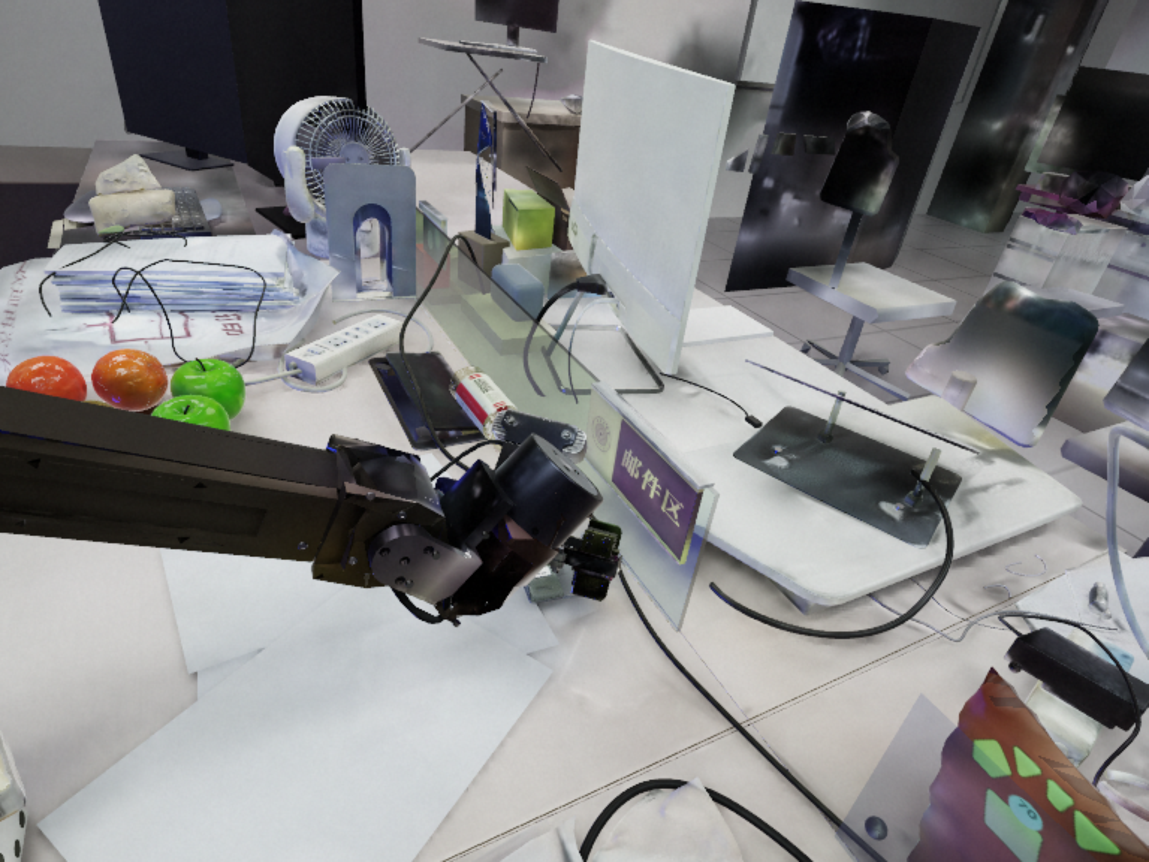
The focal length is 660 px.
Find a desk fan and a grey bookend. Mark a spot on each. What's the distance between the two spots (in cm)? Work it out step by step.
Desk fan: pixel (292, 150), depth ≈ 121.4 cm
Grey bookend: pixel (347, 195), depth ≈ 111.5 cm
Offset across the image ≈ 18.0 cm
Depth offset = 121.4 - 111.5 = 9.9 cm
Straight-line distance = √(offset across the image² + depth offset²) = √(18.0² + 9.9²) = 20.5 cm
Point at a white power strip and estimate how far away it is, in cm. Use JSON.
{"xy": [361, 340], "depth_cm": 99.9}
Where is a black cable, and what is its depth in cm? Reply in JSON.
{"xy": [754, 741], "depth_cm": 53.3}
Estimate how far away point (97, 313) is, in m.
0.972
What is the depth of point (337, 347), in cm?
96.9
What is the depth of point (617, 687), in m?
0.569
